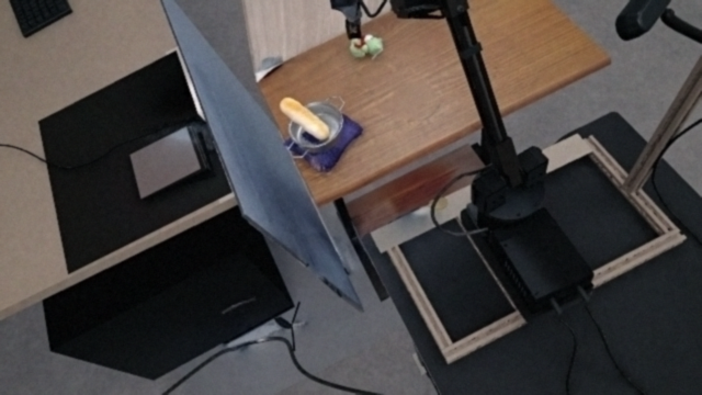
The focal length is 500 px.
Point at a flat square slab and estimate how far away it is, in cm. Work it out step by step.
Position in the image: (190, 162)
Endpoints: (135, 175), (207, 149)
Apparent size = √((207 − 135)² + (175 − 149)²) = 77 px
Actual size ≈ 14.1 cm
Distance = focal length × actual size ÷ apparent size = 500 × 14.1 ÷ 77 = 91.6 cm
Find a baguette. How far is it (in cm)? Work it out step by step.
Position in the image: (294, 115)
Endpoints: (281, 101), (328, 135)
Apparent size = √((328 − 281)² + (135 − 101)²) = 58 px
Actual size ≈ 10.3 cm
Distance = focal length × actual size ÷ apparent size = 500 × 10.3 ÷ 58 = 88.8 cm
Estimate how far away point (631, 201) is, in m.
0.81
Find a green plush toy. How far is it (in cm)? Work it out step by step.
Position in the image: (371, 45)
Endpoints: (351, 43), (382, 49)
Apparent size = √((382 − 351)² + (49 − 43)²) = 32 px
Actual size ≈ 6.5 cm
Distance = focal length × actual size ÷ apparent size = 500 × 6.5 ÷ 32 = 101.6 cm
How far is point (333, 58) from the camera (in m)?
1.02
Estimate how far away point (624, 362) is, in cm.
70.4
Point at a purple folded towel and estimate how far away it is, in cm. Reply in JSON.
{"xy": [331, 159], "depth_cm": 87.9}
